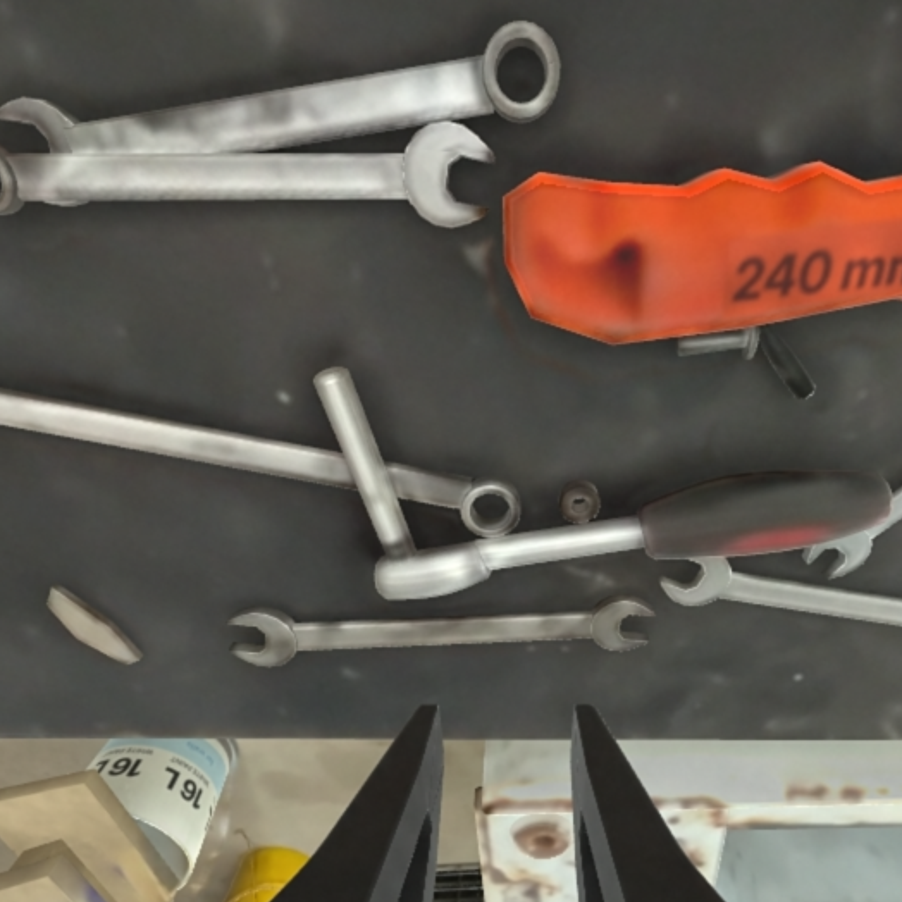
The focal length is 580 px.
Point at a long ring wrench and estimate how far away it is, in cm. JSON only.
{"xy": [262, 450], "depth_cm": 15.6}
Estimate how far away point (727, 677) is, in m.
0.204
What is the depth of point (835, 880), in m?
0.591
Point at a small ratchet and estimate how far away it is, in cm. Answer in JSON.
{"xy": [680, 518], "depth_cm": 15.3}
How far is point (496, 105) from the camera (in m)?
0.120
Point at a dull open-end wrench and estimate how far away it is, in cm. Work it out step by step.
Location: (524, 629)
Edges: (265, 636), (619, 624)
Size in the image = sqrt((619 - 265)^2 + (636 - 624)^2) = 354 px
Actual size: about 11.5 cm
Depth = focal length * actual size / size in the image = 580 * 11.5 / 354 = 18.8 cm
